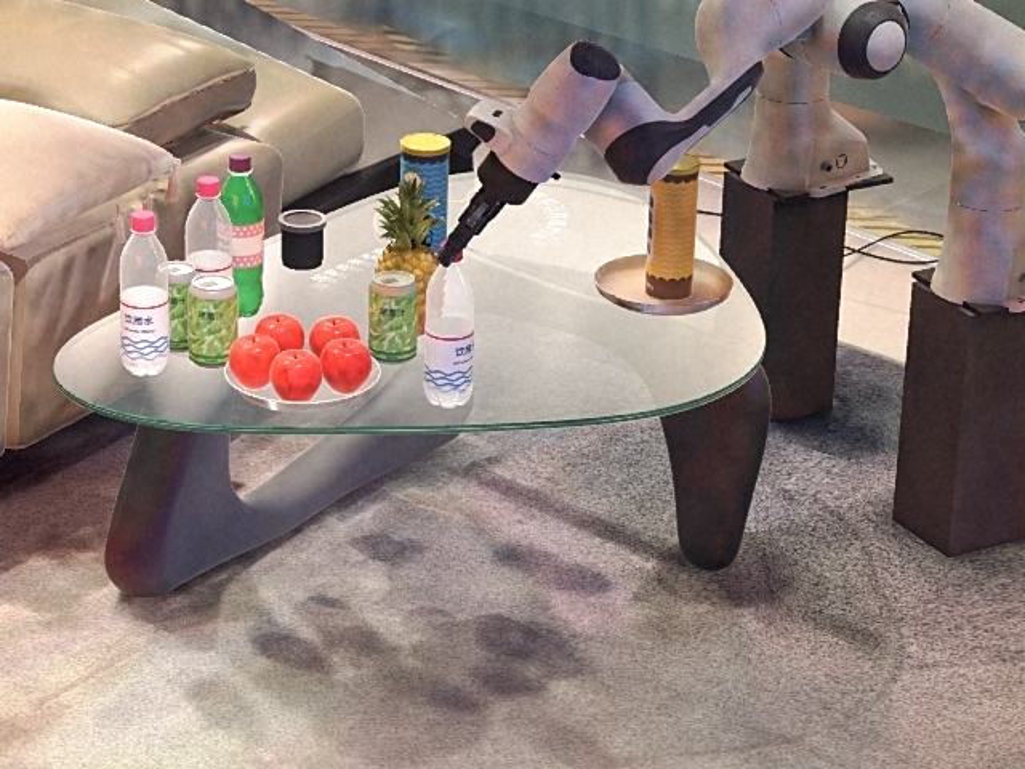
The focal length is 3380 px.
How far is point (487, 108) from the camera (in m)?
4.270
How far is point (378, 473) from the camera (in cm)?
505.5
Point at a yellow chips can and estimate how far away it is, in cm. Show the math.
Pixel: (675, 282)
Edges: (648, 225), (696, 228)
Size in the image = √((696 − 648)² + (228 − 225)²) = 48 px
Physical size ≈ 6.7 cm
Distance = focal length × physical size ÷ size in the image = 3380 × 6.7 ÷ 48 = 471.8 cm
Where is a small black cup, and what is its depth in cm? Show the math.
Pixel: (309, 231)
Edges: (280, 240), (323, 240)
Size in the image = 323 − 280 = 43 px
Physical size ≈ 6.1 cm
Distance = focal length × physical size ÷ size in the image = 3380 × 6.1 ÷ 43 = 479.5 cm
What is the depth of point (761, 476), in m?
5.150
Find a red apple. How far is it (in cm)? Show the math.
Pixel: (298, 378)
Edges: (269, 375), (323, 375)
Size in the image = 323 − 269 = 54 px
Physical size ≈ 7.0 cm
Distance = focal length × physical size ÷ size in the image = 3380 × 7.0 ÷ 54 = 438.1 cm
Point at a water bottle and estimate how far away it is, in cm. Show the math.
Pixel: (446, 292)
Edges: (424, 328), (473, 329)
Size in the image = √((473 − 424)² + (329 − 328)²) = 49 px
Physical size ≈ 6.4 cm
Distance = focal length × physical size ÷ size in the image = 3380 × 6.4 ÷ 49 = 441.5 cm
